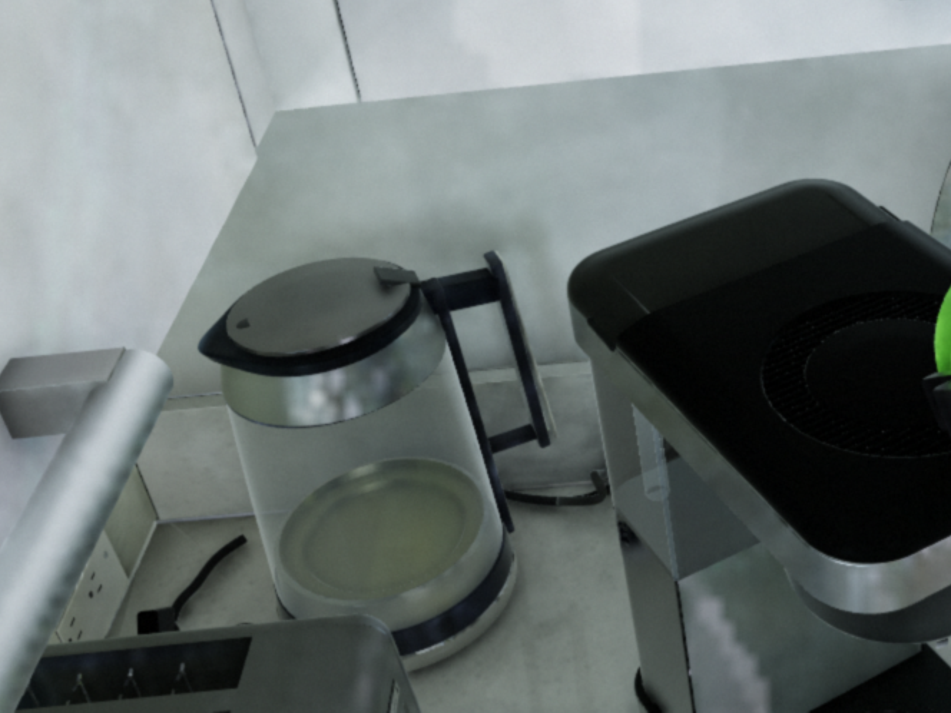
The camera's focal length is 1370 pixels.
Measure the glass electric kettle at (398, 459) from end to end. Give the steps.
Physical size ≈ 26.7 cm
Opposite edges: (337, 257), (452, 635)
Size in the image = √((452 - 337)² + (635 - 257)²) = 395 px
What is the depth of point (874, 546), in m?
0.519
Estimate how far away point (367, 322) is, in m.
0.838
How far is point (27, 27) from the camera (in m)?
0.335
